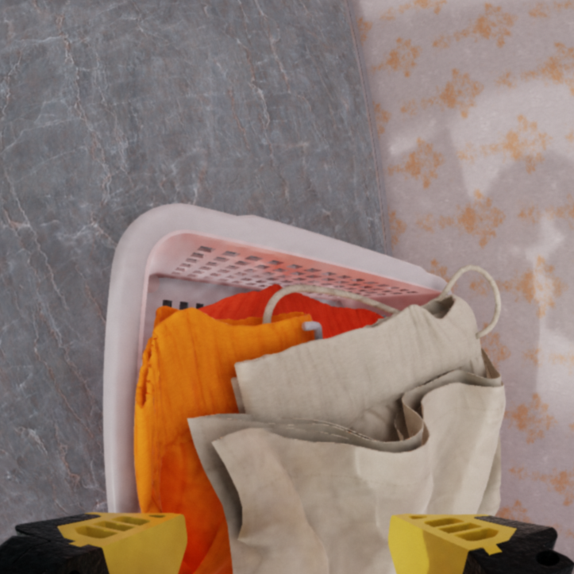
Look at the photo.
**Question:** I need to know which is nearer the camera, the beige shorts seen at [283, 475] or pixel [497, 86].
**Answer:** beige shorts seen at [283, 475]

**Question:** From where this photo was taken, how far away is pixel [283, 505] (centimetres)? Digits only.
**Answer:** 11.9

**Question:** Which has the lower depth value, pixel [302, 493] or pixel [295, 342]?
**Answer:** pixel [302, 493]

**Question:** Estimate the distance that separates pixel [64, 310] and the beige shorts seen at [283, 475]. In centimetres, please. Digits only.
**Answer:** 16.5

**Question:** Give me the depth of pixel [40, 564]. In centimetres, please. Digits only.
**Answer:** 4.4

